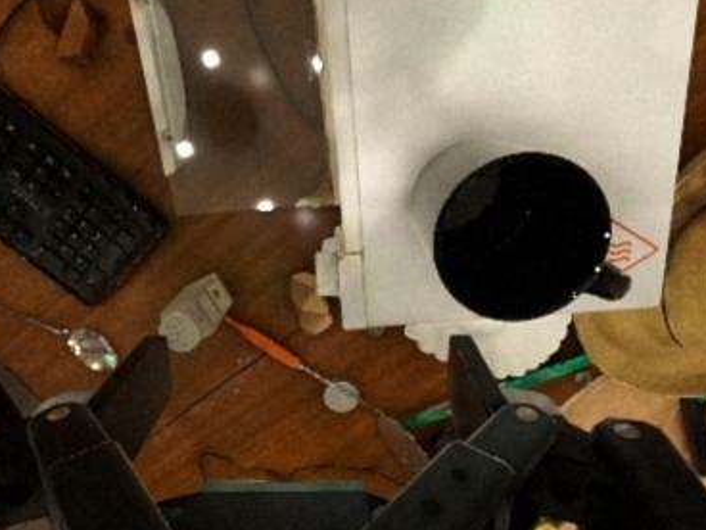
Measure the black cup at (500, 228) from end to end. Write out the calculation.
True span ≈ 8.5 cm
Endpoints: (424, 246), (607, 205)
Span in pixels = √((607 − 424)² + (246 − 205)²) = 188 px
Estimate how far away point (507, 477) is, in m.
0.08
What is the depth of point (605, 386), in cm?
58.2
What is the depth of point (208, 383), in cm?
59.5
